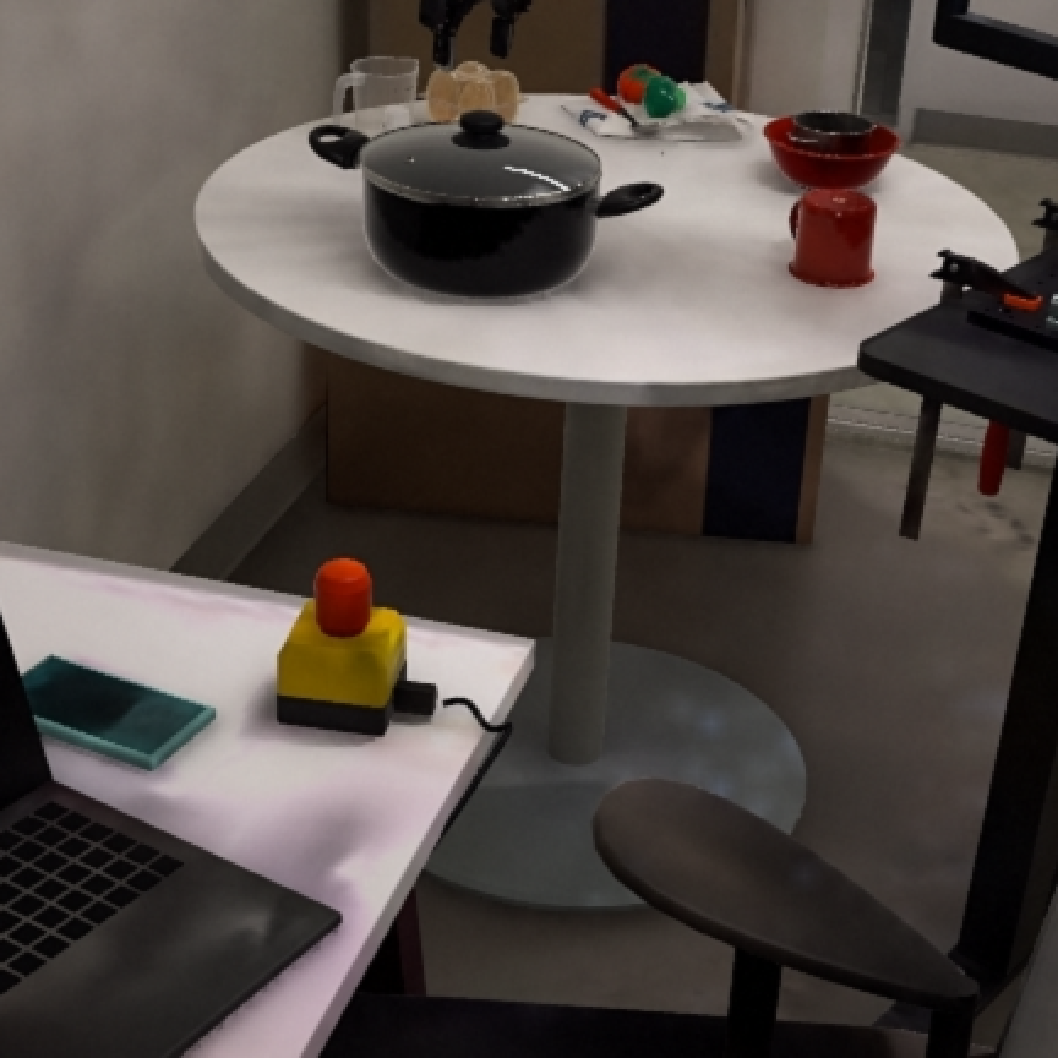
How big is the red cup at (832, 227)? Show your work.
Physical span ≈ 10.6 cm
Opposite edges: (832, 189), (832, 286)
Span in pixels = 286 - 189 = 97 px
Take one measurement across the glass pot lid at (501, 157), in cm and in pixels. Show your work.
Physical span ≈ 24.6 cm
Opposite edges: (358, 157), (599, 157)
Span in pixels = 599 - 358 = 241 px
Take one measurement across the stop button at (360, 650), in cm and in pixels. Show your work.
Physical span ≈ 10.4 cm
Opposite edges: (350, 732), (369, 579)
Span in pixels = sqrt((369 - 350)^2 + (732 - 579)^2) = 154 px
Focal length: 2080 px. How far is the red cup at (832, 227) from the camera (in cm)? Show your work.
Depth = focal length * physical span / span in pixels = 2080 * 10.6 / 97 = 227.3 cm
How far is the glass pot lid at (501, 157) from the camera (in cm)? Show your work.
Depth = focal length * physical span / span in pixels = 2080 * 24.6 / 241 = 212.3 cm
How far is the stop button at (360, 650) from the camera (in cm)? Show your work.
Depth = focal length * physical span / span in pixels = 2080 * 10.4 / 154 = 140.5 cm
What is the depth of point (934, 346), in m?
1.819
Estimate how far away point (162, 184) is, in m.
2.641
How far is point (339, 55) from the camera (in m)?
3.174
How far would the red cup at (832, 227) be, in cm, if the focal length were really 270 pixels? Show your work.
Depth = focal length * physical span / span in pixels = 270 * 10.6 / 97 = 29.5 cm
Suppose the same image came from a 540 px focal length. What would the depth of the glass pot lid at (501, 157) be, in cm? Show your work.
Depth = focal length * physical span / span in pixels = 540 * 24.6 / 241 = 55.1 cm
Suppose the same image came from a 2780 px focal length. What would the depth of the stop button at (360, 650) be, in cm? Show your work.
Depth = focal length * physical span / span in pixels = 2780 * 10.4 / 154 = 187.7 cm
